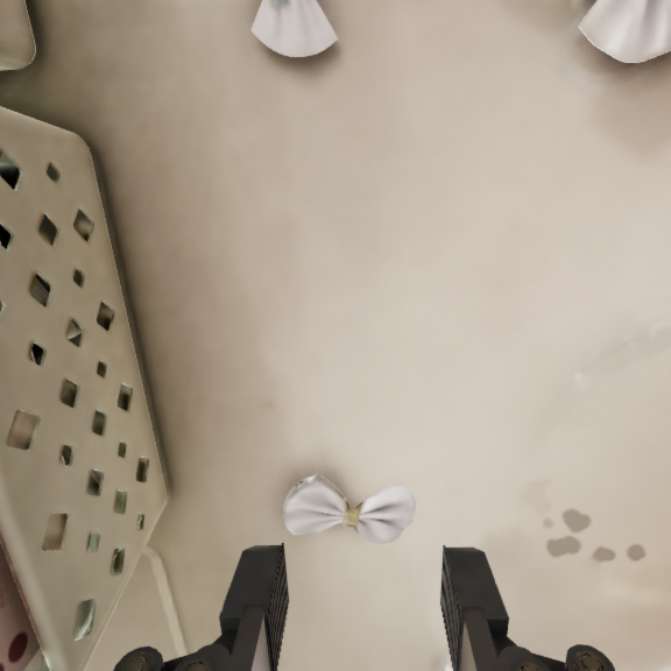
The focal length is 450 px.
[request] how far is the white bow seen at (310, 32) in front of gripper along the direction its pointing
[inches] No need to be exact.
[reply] 2 inches
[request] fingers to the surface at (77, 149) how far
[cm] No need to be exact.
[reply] 12 centimetres
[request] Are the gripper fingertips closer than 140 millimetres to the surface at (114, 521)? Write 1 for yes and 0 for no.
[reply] 1
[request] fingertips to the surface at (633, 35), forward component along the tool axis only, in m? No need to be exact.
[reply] 0.04 metres
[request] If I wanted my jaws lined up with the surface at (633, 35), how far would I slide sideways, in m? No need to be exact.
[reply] right: 0.06 metres
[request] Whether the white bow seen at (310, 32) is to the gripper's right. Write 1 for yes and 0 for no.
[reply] 0
